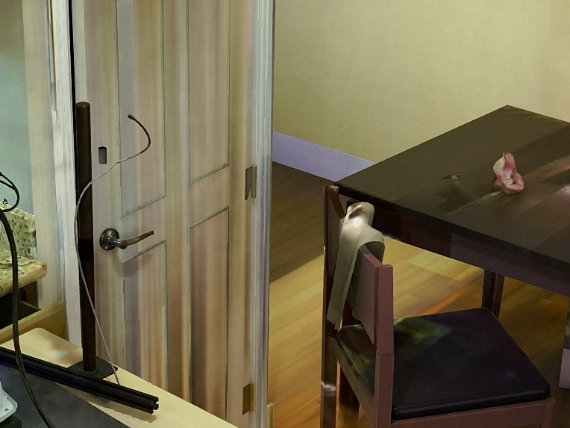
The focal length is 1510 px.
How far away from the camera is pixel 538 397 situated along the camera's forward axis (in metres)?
3.63

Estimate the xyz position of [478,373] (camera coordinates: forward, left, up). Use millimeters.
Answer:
(3679, -470, -388)

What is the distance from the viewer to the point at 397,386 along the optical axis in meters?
3.62

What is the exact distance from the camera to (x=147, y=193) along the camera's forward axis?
3.55 meters

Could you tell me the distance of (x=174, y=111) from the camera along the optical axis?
11.671 ft

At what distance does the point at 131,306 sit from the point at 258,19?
77.9 centimetres

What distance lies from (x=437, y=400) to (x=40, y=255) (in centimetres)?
99.0

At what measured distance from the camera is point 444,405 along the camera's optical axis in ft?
11.70

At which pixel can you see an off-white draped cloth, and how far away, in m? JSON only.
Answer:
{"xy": [357, 219], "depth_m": 3.500}

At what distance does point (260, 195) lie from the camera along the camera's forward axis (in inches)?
156.04

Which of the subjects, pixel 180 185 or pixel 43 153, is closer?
pixel 43 153

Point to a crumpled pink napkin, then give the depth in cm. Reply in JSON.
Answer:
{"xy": [502, 170], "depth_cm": 407.0}

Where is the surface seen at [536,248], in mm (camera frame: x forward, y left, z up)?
(3801, -629, -86)

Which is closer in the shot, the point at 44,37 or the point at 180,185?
the point at 44,37

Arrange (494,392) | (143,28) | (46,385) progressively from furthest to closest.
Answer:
(494,392), (143,28), (46,385)

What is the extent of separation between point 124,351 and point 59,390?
0.75 metres

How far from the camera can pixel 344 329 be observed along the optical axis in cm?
387.0

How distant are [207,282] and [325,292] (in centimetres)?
30.4

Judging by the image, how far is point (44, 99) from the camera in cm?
324.2
